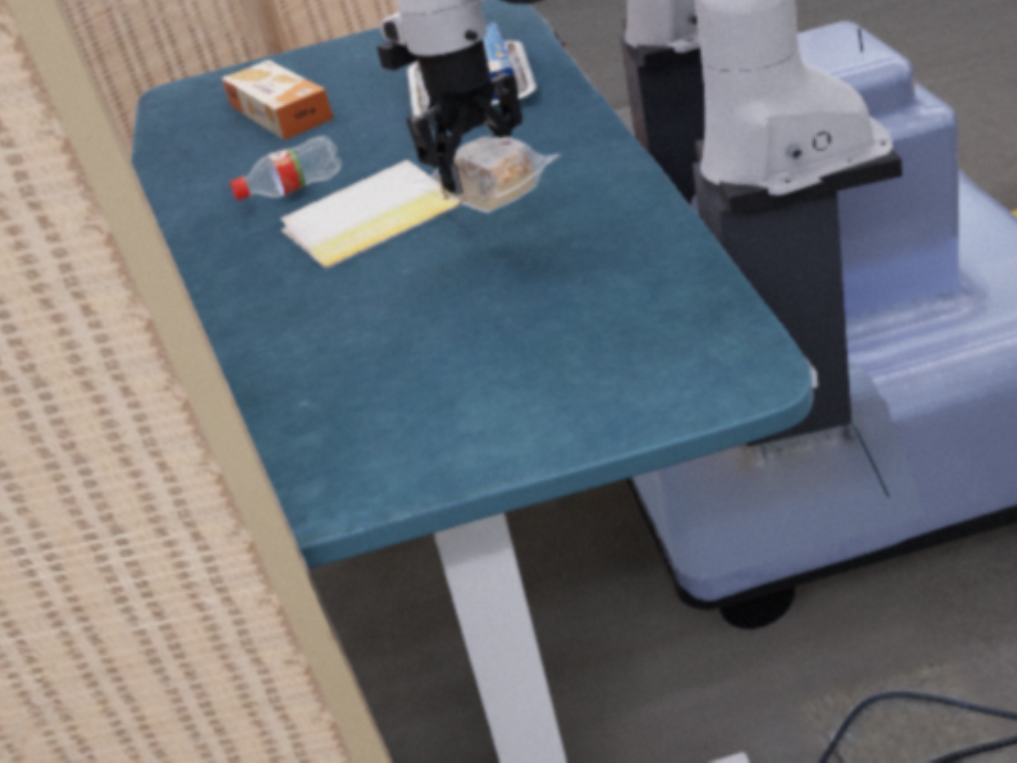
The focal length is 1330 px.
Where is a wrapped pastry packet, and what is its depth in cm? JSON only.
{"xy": [490, 178], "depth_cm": 146.2}
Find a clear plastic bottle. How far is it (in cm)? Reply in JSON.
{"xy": [311, 159], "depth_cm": 181.4}
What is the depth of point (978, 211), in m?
2.126
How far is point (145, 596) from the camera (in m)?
1.154
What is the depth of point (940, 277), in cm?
188.8
